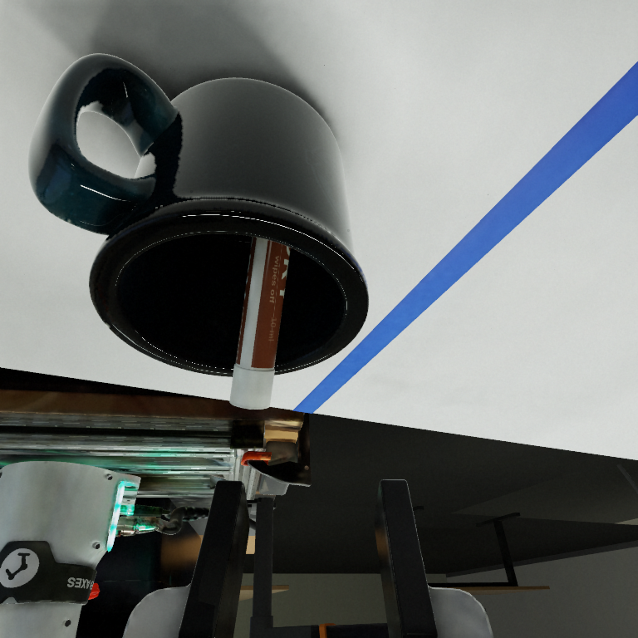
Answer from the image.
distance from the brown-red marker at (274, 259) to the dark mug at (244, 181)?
47 mm
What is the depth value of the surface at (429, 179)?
231 mm
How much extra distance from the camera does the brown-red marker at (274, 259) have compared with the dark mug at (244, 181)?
43 mm
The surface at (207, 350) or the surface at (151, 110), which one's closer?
The surface at (151, 110)
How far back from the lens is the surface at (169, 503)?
837 mm
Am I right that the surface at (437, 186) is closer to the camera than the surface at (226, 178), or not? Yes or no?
No
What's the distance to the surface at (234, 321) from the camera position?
216 mm
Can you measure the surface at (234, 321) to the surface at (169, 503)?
756 mm
